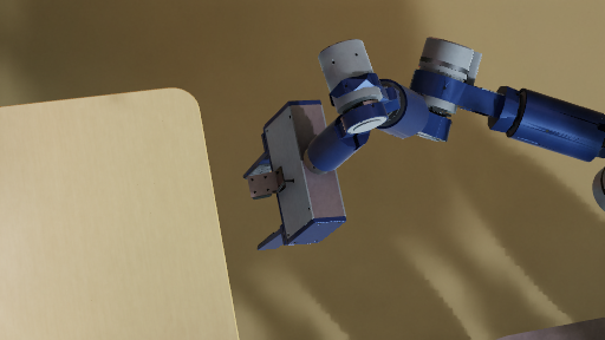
Please tell me the depth of the point at column 41, row 171 as seen from the camera. Answer: The point at column 41, row 171 sits about 2.41 m away.
How far into the scene is the point at column 194, row 129, counting from the camera? Answer: 2.44 m, roughly.
the depth at the point at column 162, row 315? Answer: Maybe 2.36 m.
Work out how far the point at column 85, row 190 is from the camera's viewpoint. Answer: Depth: 2.41 m.
The point at column 130, row 214 is how far from the camera? Answer: That's 2.40 m.
